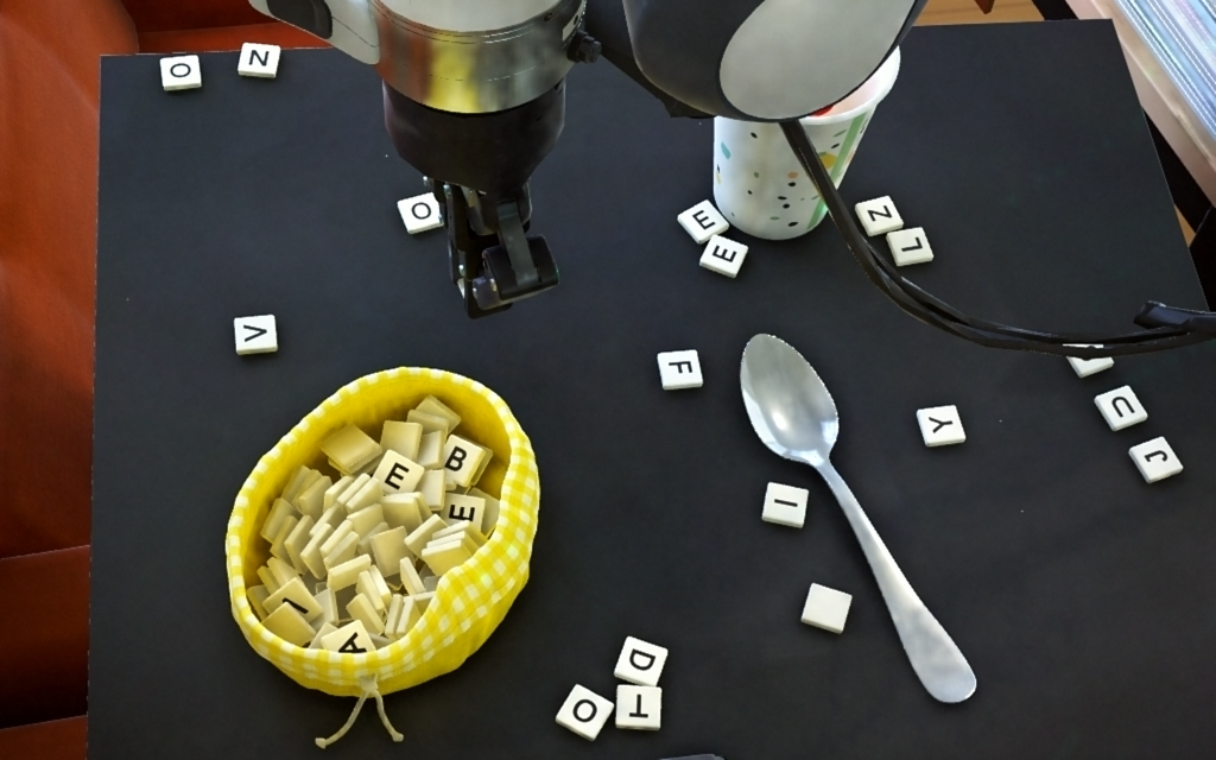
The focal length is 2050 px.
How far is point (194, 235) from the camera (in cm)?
100.9
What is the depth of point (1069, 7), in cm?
130.4
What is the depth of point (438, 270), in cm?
100.8
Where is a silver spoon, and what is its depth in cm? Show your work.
Location: (770, 401)
Endpoints: (753, 337), (941, 701)
Size in pixels = sqrt((941 - 753)**2 + (701 - 337)**2) = 410 px
Real size ~ 19.3 cm
Depth = focal length * real size / size in pixels = 2050 * 19.3 / 410 = 96.5 cm
